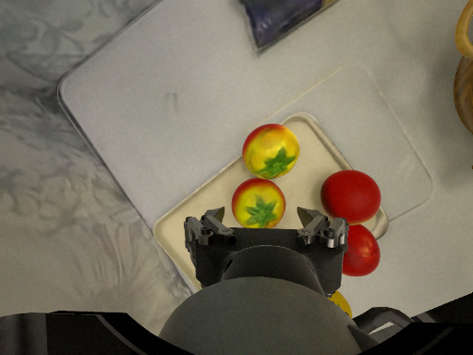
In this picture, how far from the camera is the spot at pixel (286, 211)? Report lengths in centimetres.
29.2 cm.
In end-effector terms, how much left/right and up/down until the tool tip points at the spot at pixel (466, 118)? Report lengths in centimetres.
Right: 25.9 cm / up: 11.0 cm.
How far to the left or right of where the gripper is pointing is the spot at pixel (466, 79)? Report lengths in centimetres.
Right: 23.2 cm.
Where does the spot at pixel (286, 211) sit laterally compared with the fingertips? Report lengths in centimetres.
Right: 4.3 cm.
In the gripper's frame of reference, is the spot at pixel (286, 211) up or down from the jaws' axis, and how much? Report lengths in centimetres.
Down: 2.2 cm.
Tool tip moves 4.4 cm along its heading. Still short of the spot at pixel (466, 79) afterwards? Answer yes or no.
No.
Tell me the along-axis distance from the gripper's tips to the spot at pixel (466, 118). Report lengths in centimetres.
4.4 cm.
